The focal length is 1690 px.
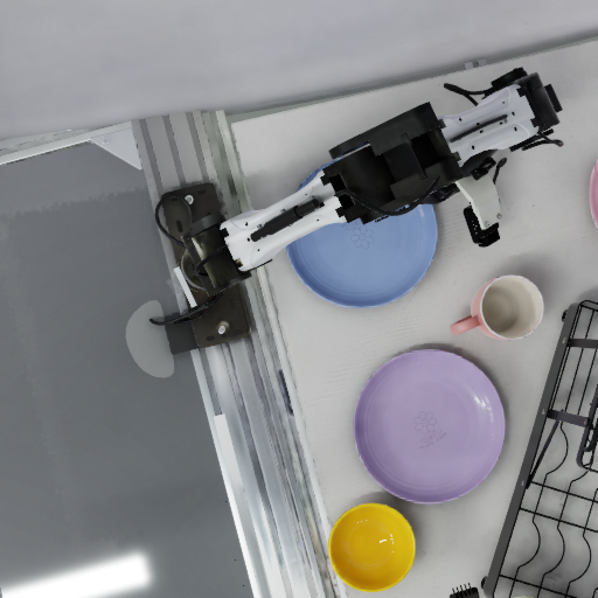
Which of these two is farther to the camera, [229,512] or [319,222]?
[229,512]

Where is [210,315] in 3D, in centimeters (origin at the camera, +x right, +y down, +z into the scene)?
(-11.2, 2.1, 214.8)

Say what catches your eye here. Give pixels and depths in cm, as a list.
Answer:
- yellow bowl [379,561]: 218.5 cm
- pink mug [502,317]: 222.0 cm
- purple plate [414,417]: 220.4 cm

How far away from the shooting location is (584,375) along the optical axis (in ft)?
7.331

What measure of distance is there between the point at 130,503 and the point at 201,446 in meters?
0.116

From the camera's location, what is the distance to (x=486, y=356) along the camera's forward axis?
87.45 inches

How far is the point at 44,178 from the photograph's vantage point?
2170 mm

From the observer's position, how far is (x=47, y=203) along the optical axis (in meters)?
2.169

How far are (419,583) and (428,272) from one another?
0.404m

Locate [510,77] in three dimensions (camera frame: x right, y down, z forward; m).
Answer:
(0.248, -0.259, 1.983)

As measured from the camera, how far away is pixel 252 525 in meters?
2.164

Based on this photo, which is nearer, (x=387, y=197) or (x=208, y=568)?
(x=387, y=197)

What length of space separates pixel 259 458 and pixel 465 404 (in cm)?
27.9

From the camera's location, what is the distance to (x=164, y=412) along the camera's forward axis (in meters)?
2.173

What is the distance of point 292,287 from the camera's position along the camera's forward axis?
7.209ft

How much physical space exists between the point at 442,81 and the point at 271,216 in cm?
41.0

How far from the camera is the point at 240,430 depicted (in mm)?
2168

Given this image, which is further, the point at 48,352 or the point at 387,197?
the point at 48,352
